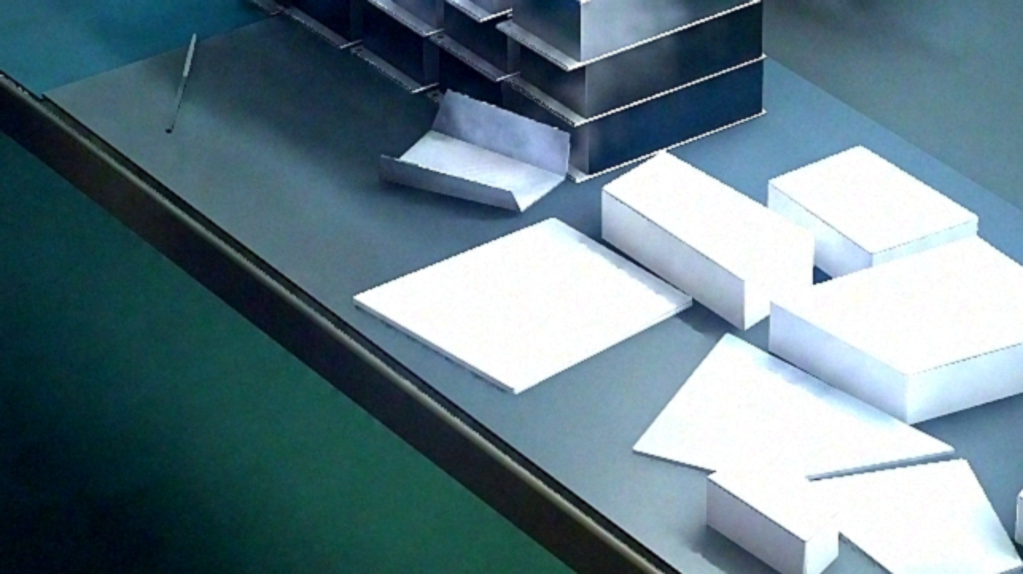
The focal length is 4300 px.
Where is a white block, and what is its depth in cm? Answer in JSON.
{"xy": [780, 508], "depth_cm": 167.1}
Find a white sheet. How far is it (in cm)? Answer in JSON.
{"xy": [732, 398], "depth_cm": 177.5}
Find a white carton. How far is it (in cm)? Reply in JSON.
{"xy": [976, 342], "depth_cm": 176.8}
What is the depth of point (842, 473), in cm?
173.1
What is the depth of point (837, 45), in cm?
206.5
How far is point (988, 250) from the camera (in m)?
1.83
